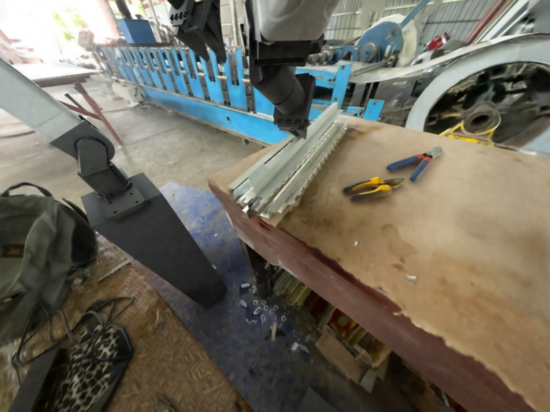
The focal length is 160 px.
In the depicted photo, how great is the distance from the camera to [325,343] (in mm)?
641

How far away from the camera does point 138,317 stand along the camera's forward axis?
534mm

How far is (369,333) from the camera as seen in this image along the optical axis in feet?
2.208

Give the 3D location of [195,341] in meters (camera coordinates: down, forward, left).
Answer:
(0.425, 0.500, 0.248)

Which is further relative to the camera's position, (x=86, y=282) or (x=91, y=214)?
(x=86, y=282)

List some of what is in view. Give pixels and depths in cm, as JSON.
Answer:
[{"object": "dark cord", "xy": [76, 341], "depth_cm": 46.2}, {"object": "long notched metal strip", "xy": [265, 183], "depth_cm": 30.5}]

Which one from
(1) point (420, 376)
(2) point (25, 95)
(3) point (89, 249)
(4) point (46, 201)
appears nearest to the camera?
(2) point (25, 95)

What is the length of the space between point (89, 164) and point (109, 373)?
0.571 metres

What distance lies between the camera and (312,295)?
84.0 centimetres

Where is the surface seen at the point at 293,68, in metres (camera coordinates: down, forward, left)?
(-0.246, 0.285, -0.033)

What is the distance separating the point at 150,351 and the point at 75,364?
0.194m

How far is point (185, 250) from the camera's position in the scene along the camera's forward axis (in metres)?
0.539

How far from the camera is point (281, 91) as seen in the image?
0.828ft

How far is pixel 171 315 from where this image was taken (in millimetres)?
537

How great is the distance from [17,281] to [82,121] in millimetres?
627

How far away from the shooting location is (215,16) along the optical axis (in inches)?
13.02

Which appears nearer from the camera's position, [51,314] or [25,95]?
[25,95]

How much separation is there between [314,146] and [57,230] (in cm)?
91.9
